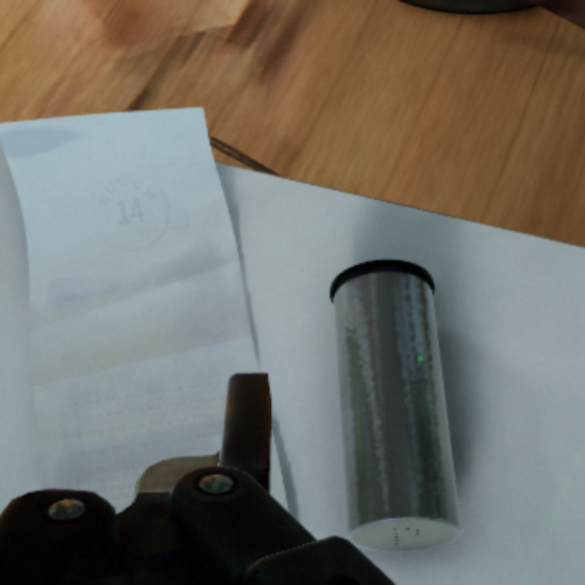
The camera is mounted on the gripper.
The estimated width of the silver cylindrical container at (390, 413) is 3.1 centimeters.
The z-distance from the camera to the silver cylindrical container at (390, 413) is 25.7 centimeters.
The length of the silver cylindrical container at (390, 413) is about 8.7 centimeters.
